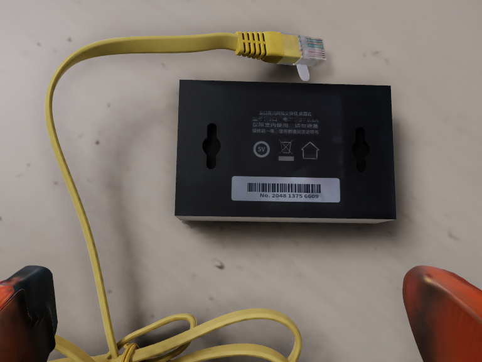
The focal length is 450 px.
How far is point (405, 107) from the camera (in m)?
0.200
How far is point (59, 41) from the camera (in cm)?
19.7
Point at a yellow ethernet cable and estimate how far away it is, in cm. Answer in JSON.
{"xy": [309, 48], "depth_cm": 19.1}
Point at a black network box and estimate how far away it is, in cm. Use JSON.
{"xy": [258, 168], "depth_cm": 16.9}
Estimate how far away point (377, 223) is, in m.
0.191
